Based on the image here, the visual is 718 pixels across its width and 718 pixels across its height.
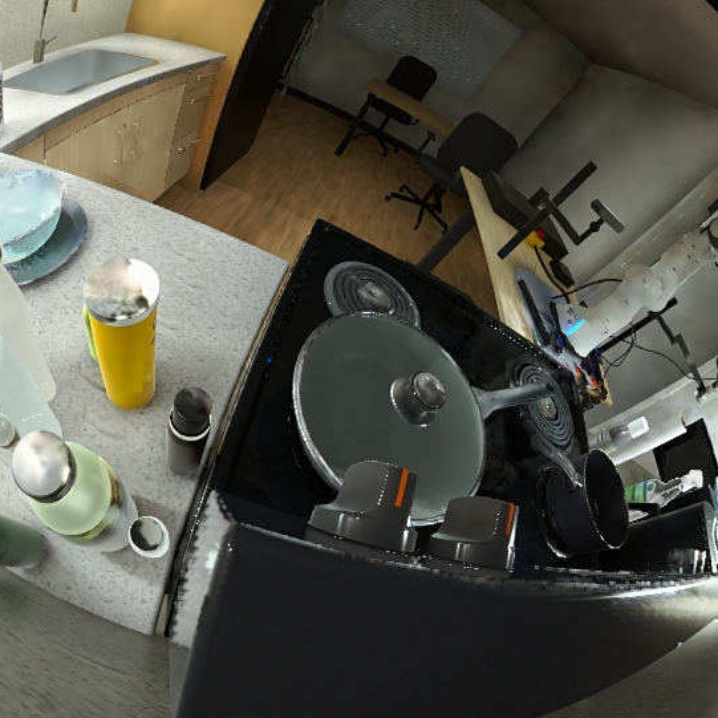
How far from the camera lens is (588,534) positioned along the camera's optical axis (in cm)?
46.6

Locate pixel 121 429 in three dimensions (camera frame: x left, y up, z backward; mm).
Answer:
(279, -79, -355)

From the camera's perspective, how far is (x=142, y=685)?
0.416 ft

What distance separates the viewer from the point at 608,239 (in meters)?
1.921

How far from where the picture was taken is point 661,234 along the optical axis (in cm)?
154.4

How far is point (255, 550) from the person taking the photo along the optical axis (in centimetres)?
7.2

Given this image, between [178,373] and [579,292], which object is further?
[579,292]

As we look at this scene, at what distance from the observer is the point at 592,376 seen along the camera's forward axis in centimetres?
118.4

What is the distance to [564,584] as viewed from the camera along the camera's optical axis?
0.114 metres

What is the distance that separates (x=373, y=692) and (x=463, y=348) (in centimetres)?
64.2

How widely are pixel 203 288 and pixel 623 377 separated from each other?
8.807ft

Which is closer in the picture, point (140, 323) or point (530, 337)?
point (140, 323)

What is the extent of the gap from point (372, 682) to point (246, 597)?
0.043m

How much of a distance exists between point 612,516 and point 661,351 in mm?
2057

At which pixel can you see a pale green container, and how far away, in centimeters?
[55,494], 12.5 centimeters

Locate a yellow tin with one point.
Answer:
[112, 291]

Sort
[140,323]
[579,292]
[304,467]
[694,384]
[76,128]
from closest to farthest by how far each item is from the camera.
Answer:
[140,323]
[304,467]
[76,128]
[694,384]
[579,292]

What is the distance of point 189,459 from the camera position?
310mm

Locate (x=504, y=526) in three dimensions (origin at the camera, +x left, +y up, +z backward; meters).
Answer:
(-0.077, -0.086, -0.164)
